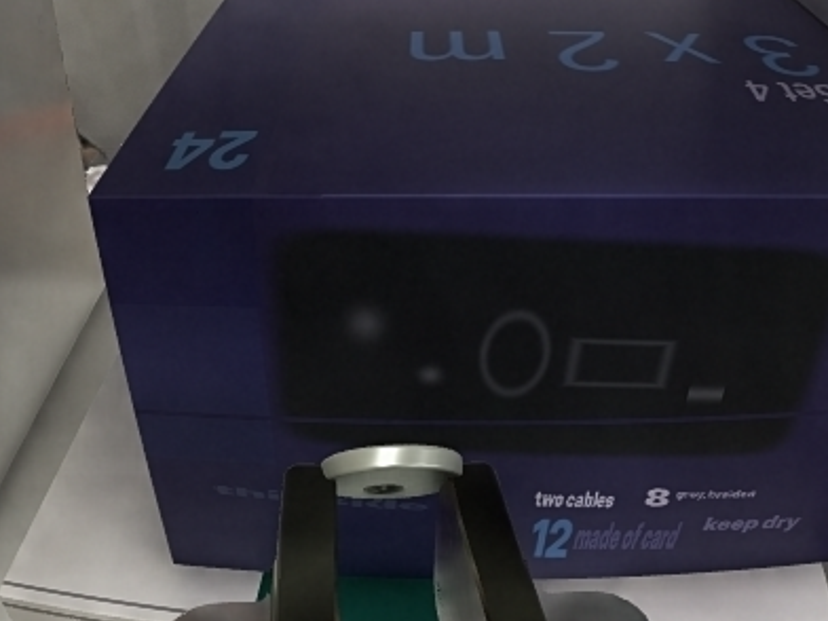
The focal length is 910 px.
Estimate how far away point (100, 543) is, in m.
0.22
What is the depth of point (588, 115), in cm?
17.9
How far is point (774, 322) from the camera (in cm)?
15.8
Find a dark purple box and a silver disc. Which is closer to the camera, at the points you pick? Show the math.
Dark purple box: pixel (676, 273), depth: about 15.6 cm
Silver disc: pixel (410, 474), depth: about 11.0 cm
Depths: 11.0 < 15.6
Closer: silver disc
